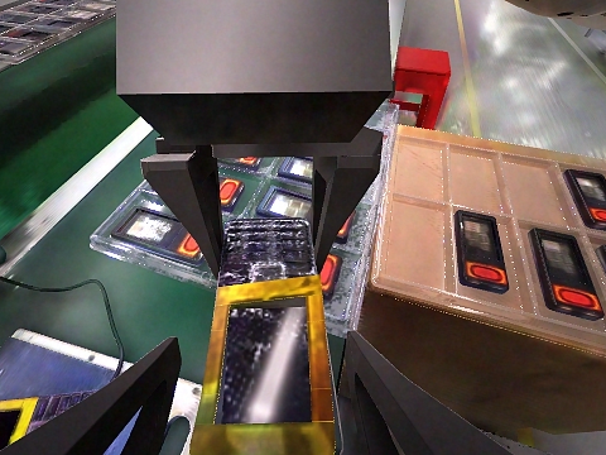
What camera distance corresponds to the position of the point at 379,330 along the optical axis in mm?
469

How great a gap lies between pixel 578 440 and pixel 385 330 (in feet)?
3.10

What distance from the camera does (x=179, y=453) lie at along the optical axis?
23.3cm

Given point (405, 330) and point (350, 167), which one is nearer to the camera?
point (350, 167)

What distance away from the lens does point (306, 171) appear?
0.44 meters

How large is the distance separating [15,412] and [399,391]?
30.7cm

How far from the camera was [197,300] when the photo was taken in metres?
0.32

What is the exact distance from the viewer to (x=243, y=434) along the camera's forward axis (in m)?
0.10

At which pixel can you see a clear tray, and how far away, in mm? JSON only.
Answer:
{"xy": [437, 169], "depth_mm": 539}

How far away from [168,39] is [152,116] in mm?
13

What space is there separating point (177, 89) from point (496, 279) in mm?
440

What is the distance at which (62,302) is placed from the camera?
30.2cm

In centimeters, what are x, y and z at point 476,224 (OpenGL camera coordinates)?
(25.2, 0.5, -44.9)

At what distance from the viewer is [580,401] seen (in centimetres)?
46.3

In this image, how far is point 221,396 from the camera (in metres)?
0.12

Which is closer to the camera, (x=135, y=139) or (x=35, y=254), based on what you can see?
(x=35, y=254)

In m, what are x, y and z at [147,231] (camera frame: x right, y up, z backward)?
(-0.198, -0.005, -0.352)

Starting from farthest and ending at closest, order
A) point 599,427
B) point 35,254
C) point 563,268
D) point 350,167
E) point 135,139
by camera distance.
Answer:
point 599,427
point 135,139
point 563,268
point 35,254
point 350,167
